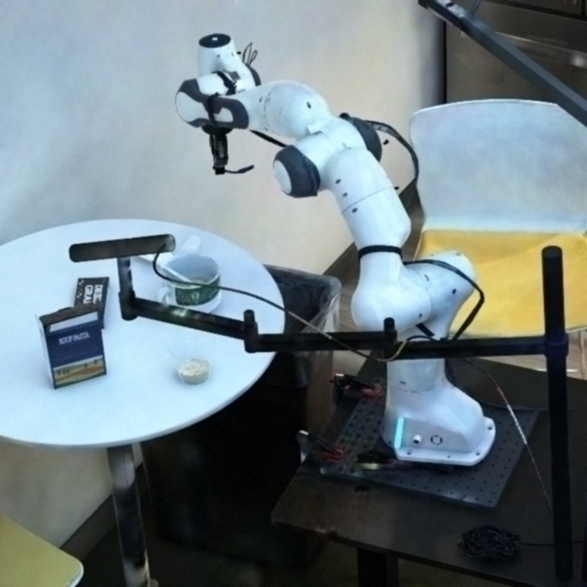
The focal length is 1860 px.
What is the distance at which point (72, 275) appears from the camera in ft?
12.894

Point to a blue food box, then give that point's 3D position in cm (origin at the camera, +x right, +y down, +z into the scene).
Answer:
[79, 343], at (-41.3, 9.6, 358.5)

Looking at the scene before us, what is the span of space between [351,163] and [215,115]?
0.415 m

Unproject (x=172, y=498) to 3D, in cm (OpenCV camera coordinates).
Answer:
(-30.3, 51.5, 466.4)

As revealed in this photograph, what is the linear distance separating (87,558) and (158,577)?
20.1 centimetres

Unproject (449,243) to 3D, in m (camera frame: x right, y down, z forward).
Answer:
(0.377, -0.121, 4.482)

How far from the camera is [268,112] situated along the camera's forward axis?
3.627 meters

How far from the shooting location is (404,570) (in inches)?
183.05

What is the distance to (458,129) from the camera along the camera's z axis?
4.378 m

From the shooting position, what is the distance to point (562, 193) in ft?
14.584

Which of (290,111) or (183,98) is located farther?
(183,98)

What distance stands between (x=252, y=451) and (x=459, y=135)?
2.958 feet

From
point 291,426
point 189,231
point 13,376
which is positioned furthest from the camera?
point 291,426

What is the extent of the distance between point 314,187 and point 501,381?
2.081 feet

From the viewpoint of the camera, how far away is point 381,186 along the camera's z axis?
3451 millimetres

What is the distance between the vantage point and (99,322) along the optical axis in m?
3.572

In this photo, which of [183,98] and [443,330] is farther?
[183,98]

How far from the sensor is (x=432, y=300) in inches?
134.92
